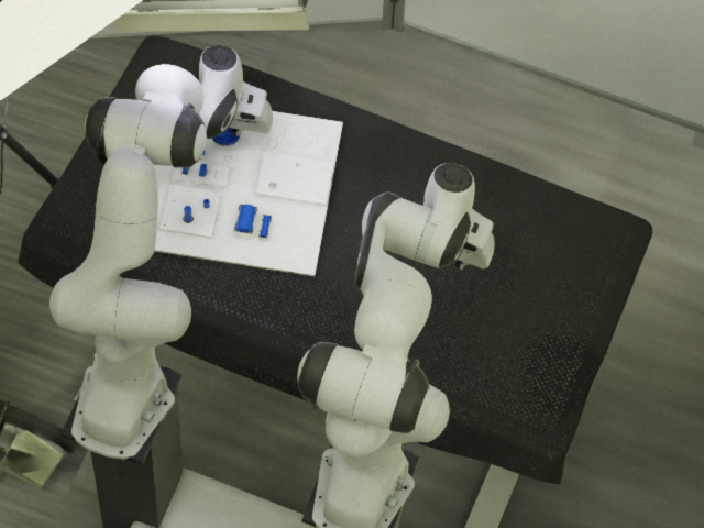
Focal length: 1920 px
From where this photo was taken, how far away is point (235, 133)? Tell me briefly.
The distance between the lens and point (235, 133) is 13.3 feet.
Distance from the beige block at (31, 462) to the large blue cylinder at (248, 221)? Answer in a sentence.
Taking depth into account, the large blue cylinder at (248, 221) and the beige block at (31, 462) are 3.0 feet apart.
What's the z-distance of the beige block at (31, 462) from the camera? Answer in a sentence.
The camera is separated from the beige block at (31, 462) by 14.7 feet.
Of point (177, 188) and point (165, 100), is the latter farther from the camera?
No
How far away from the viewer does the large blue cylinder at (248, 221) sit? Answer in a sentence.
The camera's distance to the large blue cylinder at (248, 221) comes out to 13.0 feet.
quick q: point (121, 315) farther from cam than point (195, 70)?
No
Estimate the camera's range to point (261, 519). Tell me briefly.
The photo places point (261, 519) at a depth of 13.9 feet.
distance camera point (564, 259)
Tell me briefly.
The camera sees point (564, 259) at a depth of 13.1 feet.
